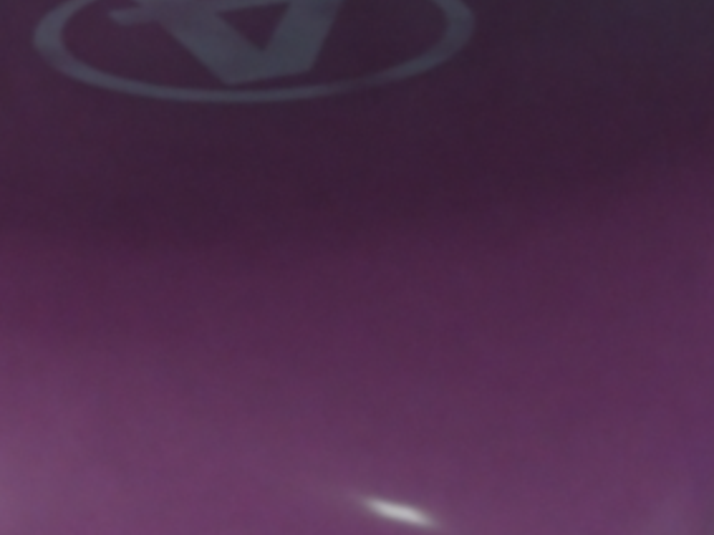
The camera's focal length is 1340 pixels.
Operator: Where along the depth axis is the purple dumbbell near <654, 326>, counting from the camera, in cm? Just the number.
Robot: 4.9
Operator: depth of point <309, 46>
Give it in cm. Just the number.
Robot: 6.9
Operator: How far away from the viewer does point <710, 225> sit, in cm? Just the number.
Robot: 5.3
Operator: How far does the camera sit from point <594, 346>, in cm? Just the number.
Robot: 4.8
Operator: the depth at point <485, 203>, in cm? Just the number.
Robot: 5.2
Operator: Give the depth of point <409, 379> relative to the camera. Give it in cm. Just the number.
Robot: 4.6
